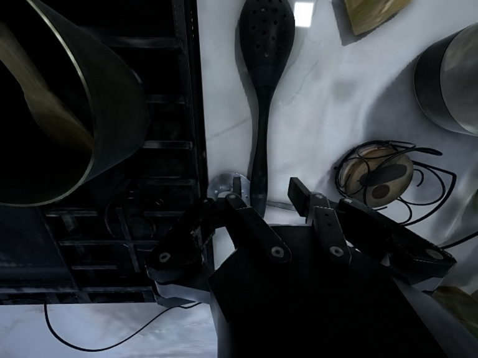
Looking at the gripper, is the black spoon located at x=269, y=71 off to its left or its right?
Going by the photo, right.
What's the distance from the claw tips to the stove grate located at x=170, y=46?
Something like 19.6 centimetres.
Gripper-to-wooden cooking spoon located at x=40, y=104 alignment offset, please.
Move the gripper 22.6 centimetres left and 7.6 centimetres up.
Would the hand remain short of the wire basket located at x=365, y=184 following a 1.6 centimetres forward move along its axis?
yes
Please find the distance between the point at x=221, y=96 and the gripper's fingertips.
I estimate 15.8 centimetres.
